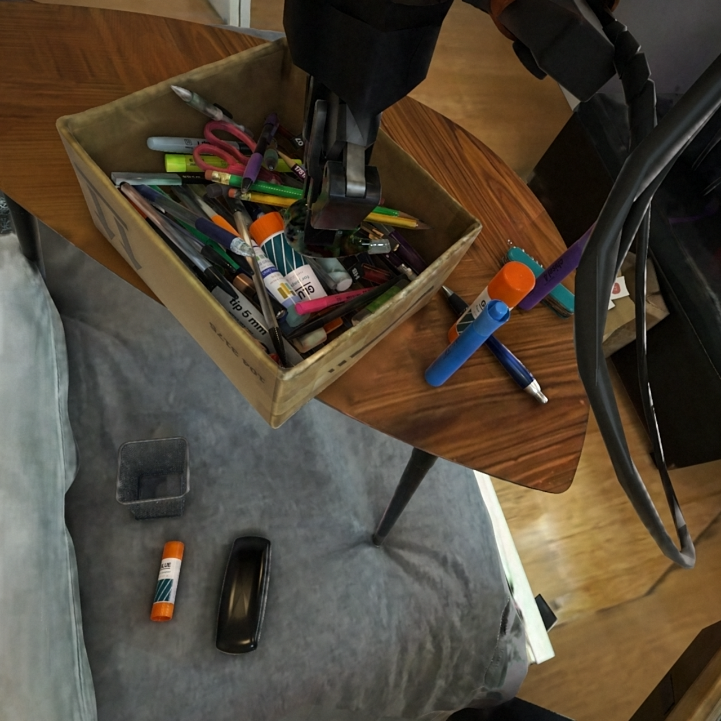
Say the depth of the point at <258, 438>. (Unit: cm)
85.9 cm
Distance between the black case at <246, 562> and the mesh pen holder at <150, 499> please
(Unit: cm)
17.2 cm
Which object lies further away from the lens, the point at <239, 351> or the black case at <246, 562>?
the black case at <246, 562>
I'd like to know the distance between the point at <239, 351> and the point at <258, 438>. (Unit: cm)
57.9 cm
What's the range from the camera to the mesh pen holder at <150, 499> in cm?
68.4 cm
checking depth order, the point at <544, 455> or the point at <294, 614> nearer the camera?
the point at <544, 455>
Estimate the distance from the camera to the point at <262, 661>. (Unit: cm)
70.3 cm
Taking the point at <455, 699> as the closer one, how much farther is the point at <591, 179> in cm?
84.2 cm
